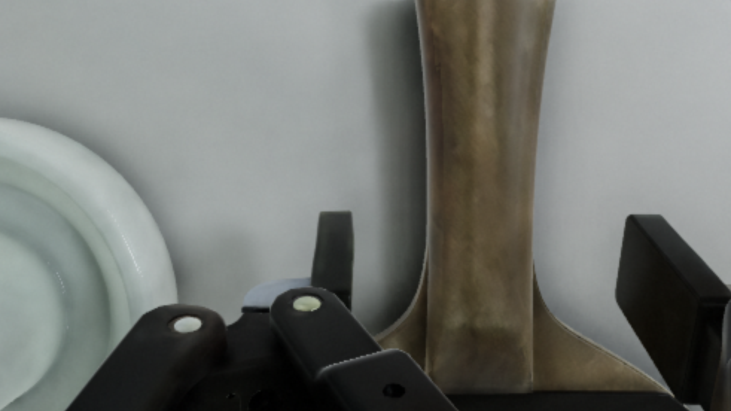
* **distance from fingertips to the spot at 499,221:** 11 millimeters
* **hand-frame displacement to the spot at 319,124:** 38 millimeters to the left; 16 millimeters up; 36 millimeters forward
